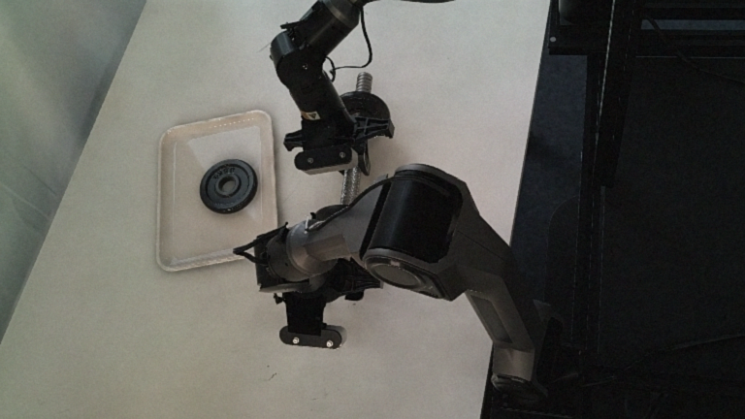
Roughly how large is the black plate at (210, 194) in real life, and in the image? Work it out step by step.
Real span ≈ 9.5 cm
Edge pixels: (199, 186), (257, 186)
Span in the image = 257 − 199 = 58 px
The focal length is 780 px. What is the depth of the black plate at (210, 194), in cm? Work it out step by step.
Distance = focal length × real span ÷ span in the image = 780 × 9.5 ÷ 58 = 127.8 cm
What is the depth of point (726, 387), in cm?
97.0
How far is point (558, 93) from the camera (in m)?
2.057
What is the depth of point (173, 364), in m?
1.133
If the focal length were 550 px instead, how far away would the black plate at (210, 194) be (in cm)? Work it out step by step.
Distance = focal length × real span ÷ span in the image = 550 × 9.5 ÷ 58 = 90.1 cm
